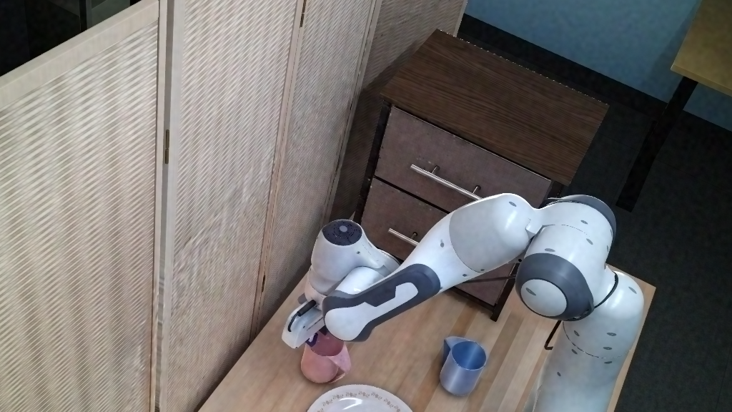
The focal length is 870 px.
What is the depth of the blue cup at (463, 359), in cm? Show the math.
True size ≈ 12.3 cm
Endpoints: (460, 395), (466, 339)
Size in pixels = √((466 − 460)² + (395 − 339)²) = 56 px
Distance from the camera = focal length × true size ÷ size in pixels = 870 × 12.3 ÷ 56 = 191.1 cm
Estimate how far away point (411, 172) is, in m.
1.906
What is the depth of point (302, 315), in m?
1.590
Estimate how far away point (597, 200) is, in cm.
132.0
